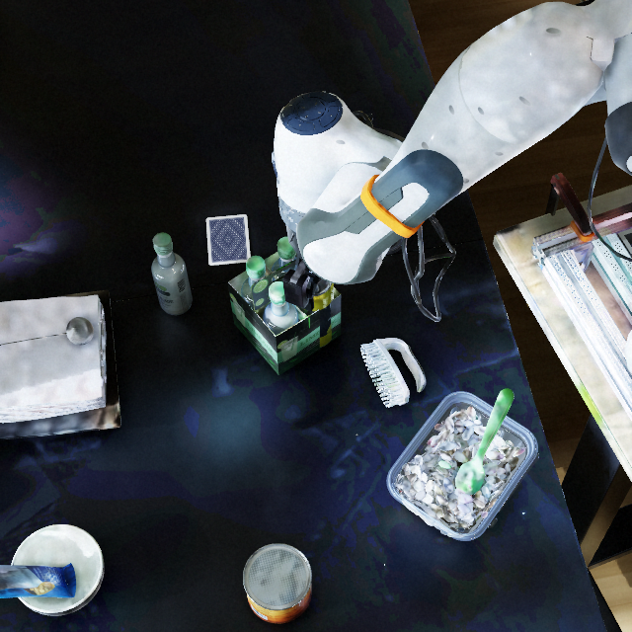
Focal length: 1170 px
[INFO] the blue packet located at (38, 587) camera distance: 4.8 feet.
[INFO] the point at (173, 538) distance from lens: 5.1 feet.
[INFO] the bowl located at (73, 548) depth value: 5.0 feet.
